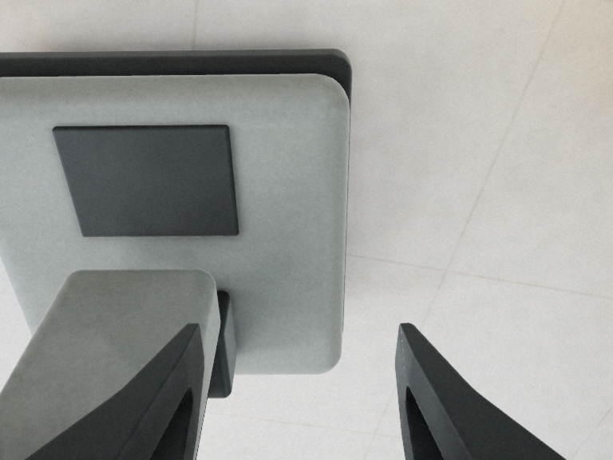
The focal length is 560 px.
estimated 3D distance, pixel x=165, y=239 to pixel x=92, y=120: 17.2 centimeters
viewer distance to pixel x=92, y=120: 62.3 centimeters
camera depth of pixel x=191, y=331: 12.6 centimeters
